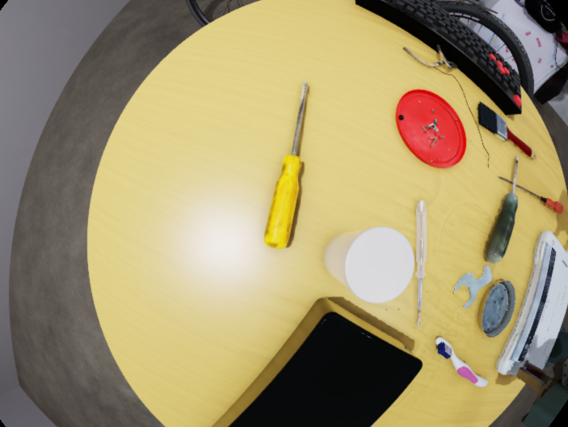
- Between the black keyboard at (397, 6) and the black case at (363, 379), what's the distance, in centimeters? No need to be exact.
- 53 centimetres
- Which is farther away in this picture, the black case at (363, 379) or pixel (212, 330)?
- Pixel (212, 330)
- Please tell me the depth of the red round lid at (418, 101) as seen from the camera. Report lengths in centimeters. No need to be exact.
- 28 centimetres
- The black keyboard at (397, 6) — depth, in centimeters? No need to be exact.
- 26 centimetres
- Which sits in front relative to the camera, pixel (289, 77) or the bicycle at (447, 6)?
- Pixel (289, 77)
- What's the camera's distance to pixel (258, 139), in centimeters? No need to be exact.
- 27 centimetres
